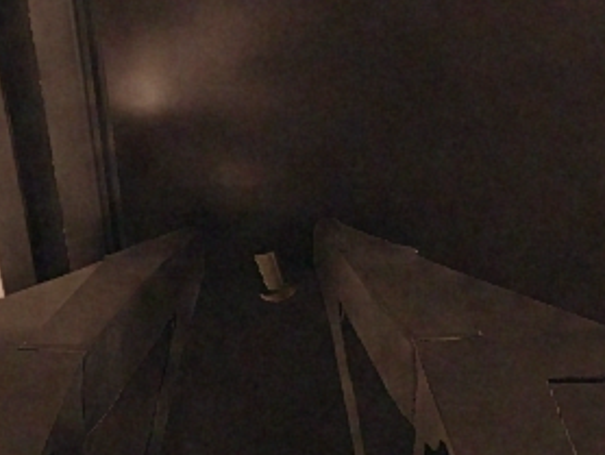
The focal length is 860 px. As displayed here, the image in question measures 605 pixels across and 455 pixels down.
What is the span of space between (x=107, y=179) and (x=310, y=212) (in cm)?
4.0

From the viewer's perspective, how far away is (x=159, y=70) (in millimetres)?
151

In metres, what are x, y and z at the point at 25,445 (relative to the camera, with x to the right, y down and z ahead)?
(-0.027, 0.021, 0.082)

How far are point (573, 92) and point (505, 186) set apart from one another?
21 millimetres

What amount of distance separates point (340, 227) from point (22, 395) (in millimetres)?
82

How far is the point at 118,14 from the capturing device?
0.14 metres

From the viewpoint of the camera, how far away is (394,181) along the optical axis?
0.543 feet

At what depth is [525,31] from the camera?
0.496ft

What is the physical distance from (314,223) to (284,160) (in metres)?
0.01

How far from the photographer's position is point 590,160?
0.543ft

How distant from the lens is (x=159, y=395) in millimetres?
137

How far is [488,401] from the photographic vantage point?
89mm

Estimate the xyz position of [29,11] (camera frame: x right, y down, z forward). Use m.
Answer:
(-0.040, -0.032, 0.124)

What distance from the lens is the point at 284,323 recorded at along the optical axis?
0.18 meters
